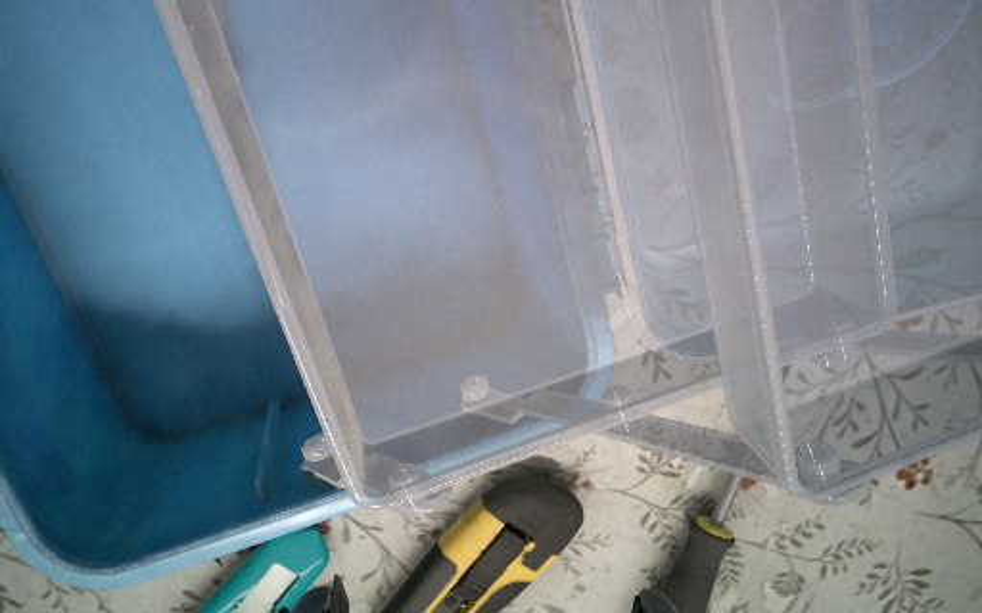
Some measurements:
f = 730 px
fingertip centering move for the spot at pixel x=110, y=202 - 11.7 centimeters left, 0.5 centimeters up
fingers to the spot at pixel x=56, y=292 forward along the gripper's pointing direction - 13.0 centimeters
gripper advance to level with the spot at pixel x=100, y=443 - 10.6 centimeters
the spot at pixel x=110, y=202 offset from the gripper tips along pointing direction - 14.4 centimeters
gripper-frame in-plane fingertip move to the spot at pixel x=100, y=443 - 11.9 centimeters left, 5.8 centimeters down
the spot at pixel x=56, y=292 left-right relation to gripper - left
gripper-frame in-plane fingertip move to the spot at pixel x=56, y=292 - 13.3 centimeters left, 1.9 centimeters down
